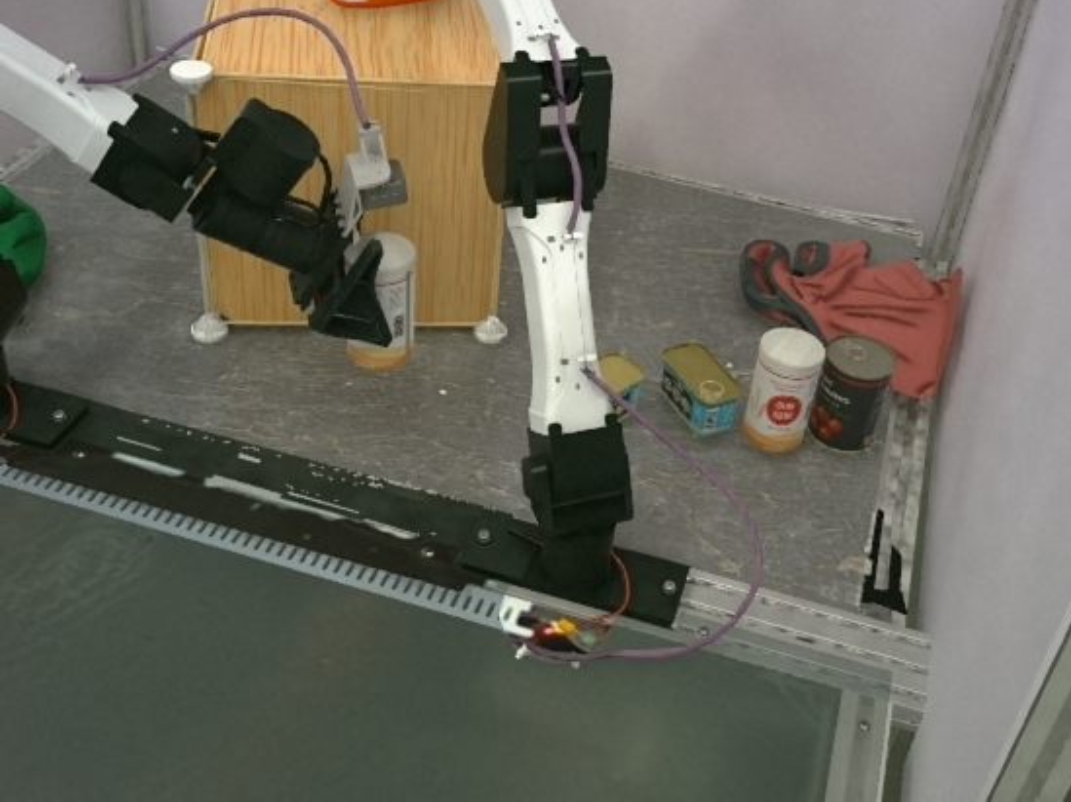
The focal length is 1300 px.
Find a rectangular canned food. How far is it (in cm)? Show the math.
Pixel: (693, 401)
Edges: (664, 349), (731, 423)
Span in pixels = √((731 − 664)² + (423 − 349)²) = 100 px
Real span ≈ 10.8 cm
Distance from the camera = focal length × real span / span in pixels = 1300 × 10.8 / 100 = 140.4 cm
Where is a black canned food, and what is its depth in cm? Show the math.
Pixel: (830, 420)
Edges: (832, 450), (867, 335)
Span in pixels = √((867 − 832)² + (450 − 335)²) = 120 px
Real span ≈ 12.6 cm
Distance from the camera = focal length × real span / span in pixels = 1300 × 12.6 / 120 = 136.5 cm
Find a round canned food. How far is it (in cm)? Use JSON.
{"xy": [396, 319], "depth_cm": 121.5}
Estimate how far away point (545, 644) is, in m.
1.114
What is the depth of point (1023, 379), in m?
1.019
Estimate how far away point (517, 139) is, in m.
1.046
